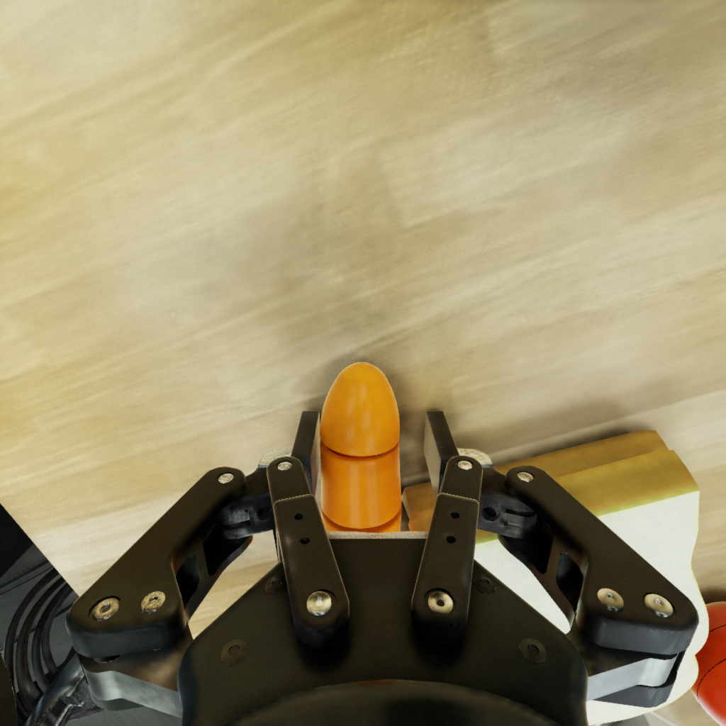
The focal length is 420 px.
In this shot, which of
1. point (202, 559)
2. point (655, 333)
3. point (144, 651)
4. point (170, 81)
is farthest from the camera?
point (655, 333)

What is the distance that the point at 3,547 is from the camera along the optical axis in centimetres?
40.3

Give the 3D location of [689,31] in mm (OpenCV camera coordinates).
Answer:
(103, -104, 133)

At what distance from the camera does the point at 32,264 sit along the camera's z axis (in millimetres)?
167

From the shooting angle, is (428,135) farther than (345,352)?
No

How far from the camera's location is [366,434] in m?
0.16

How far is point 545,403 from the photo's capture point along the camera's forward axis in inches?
7.26

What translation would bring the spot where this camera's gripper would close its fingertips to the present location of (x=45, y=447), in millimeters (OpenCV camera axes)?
(-155, 11, 10)

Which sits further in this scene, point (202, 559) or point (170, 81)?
point (170, 81)

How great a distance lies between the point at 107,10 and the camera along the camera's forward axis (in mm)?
135

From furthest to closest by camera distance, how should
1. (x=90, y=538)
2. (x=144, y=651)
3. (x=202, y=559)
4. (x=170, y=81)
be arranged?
1. (x=90, y=538)
2. (x=170, y=81)
3. (x=202, y=559)
4. (x=144, y=651)

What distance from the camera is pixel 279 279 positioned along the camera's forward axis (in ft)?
0.55

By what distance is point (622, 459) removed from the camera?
17.9cm

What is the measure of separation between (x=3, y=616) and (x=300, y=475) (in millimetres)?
1786

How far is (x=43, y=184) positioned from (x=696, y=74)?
9.00 inches

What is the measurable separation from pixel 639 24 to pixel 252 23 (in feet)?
0.40

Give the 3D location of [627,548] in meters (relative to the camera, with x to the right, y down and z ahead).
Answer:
(0.067, 0.047, 0.108)

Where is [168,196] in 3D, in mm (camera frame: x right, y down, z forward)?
(-72, -61, 156)

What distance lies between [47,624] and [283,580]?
16.09 inches

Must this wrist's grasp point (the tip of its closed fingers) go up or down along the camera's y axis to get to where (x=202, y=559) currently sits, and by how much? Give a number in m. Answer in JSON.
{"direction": "down", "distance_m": 0.027}

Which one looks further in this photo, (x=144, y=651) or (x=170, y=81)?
(x=170, y=81)

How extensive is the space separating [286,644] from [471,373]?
12.4cm

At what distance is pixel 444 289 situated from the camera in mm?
167

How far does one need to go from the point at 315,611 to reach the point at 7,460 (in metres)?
0.20

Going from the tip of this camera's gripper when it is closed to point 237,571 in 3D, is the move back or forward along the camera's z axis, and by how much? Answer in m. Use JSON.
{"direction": "forward", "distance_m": 0.038}

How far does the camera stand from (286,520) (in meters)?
0.11

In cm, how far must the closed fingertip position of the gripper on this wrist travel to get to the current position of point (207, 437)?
7.7
